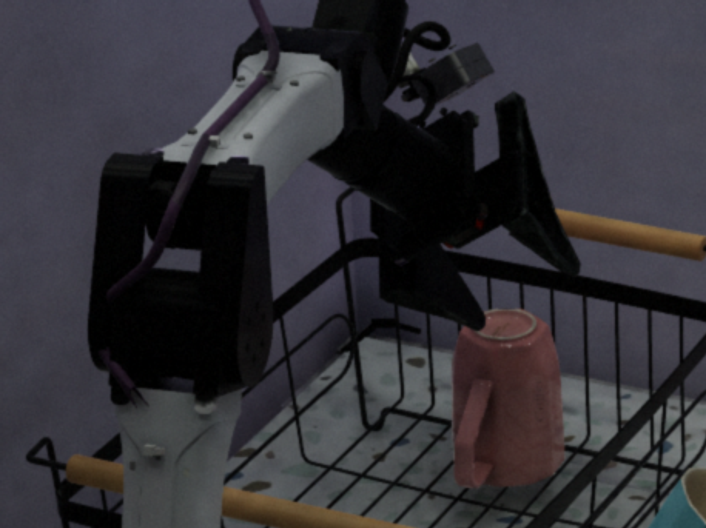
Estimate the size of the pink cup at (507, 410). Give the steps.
True size ≈ 12.9 cm
Edges: (507, 307), (507, 486)
Size in the image = 486 − 307 = 179 px
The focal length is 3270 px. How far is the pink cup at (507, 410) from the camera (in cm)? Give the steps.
Distance from the camera = focal length × true size ÷ size in the image = 3270 × 12.9 ÷ 179 = 235.7 cm
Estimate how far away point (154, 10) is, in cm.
231.0
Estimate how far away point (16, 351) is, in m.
2.233
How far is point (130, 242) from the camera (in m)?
1.853
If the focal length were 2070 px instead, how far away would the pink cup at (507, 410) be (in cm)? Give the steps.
Distance from the camera = focal length × true size ÷ size in the image = 2070 × 12.9 ÷ 179 = 149.2 cm
